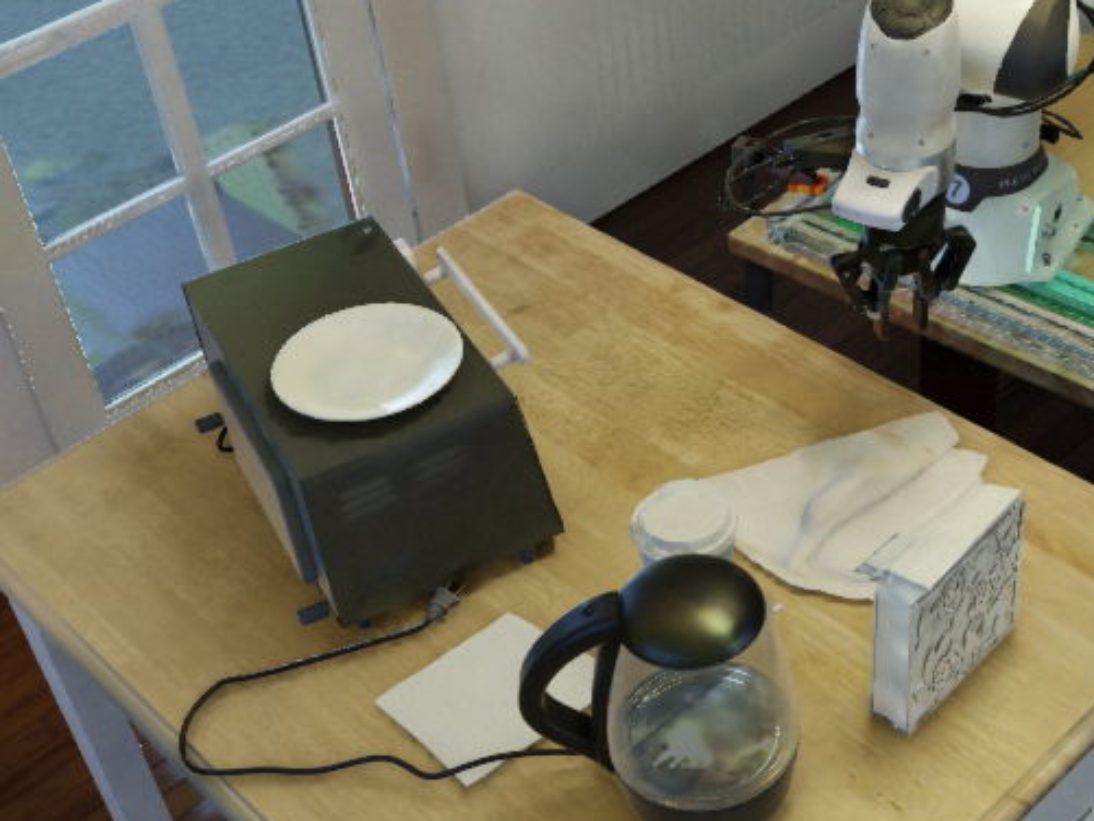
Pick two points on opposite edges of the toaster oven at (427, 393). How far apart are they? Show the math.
Real span ≈ 29.1 cm
Edges: (242, 468), (528, 354)
Apparent span = √((528 − 242)² + (468 − 354)²) = 308 px
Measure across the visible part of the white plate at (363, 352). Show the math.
Real span ≈ 17.3 cm
Edges: (270, 381), (462, 343)
Apparent span = √((462 − 270)² + (381 − 343)²) = 196 px
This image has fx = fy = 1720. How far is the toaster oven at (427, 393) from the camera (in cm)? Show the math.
Depth = focal length × real span / apparent span = 1720 × 29.1 / 308 = 162.5 cm
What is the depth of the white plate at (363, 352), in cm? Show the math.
Depth = focal length × real span / apparent span = 1720 × 17.3 / 196 = 151.8 cm
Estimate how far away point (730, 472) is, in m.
1.709
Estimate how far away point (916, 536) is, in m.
1.376
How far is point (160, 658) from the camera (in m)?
1.597
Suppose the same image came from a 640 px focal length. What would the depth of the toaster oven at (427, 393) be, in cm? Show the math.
Depth = focal length × real span / apparent span = 640 × 29.1 / 308 = 60.5 cm
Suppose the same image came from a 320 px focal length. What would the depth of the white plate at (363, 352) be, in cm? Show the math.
Depth = focal length × real span / apparent span = 320 × 17.3 / 196 = 28.2 cm
